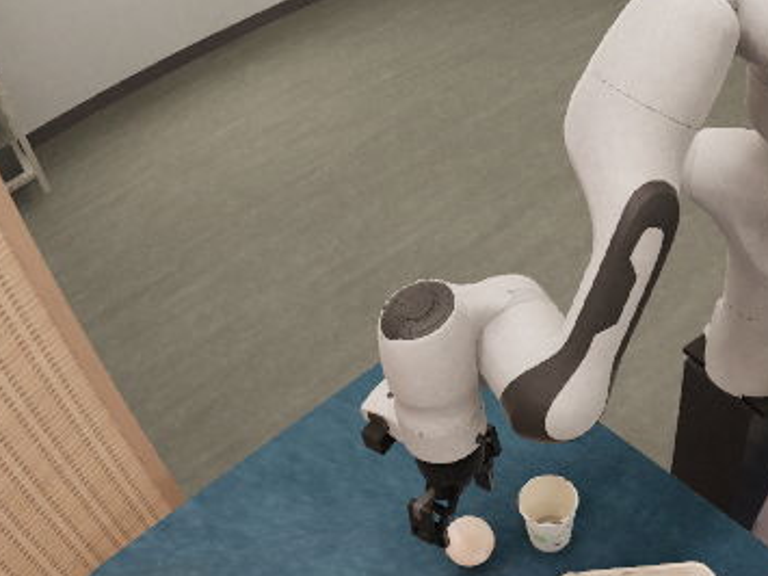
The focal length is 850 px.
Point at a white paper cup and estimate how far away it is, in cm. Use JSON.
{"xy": [550, 494], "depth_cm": 106.4}
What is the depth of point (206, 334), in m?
2.492
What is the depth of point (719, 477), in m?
1.337
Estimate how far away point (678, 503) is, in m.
1.090
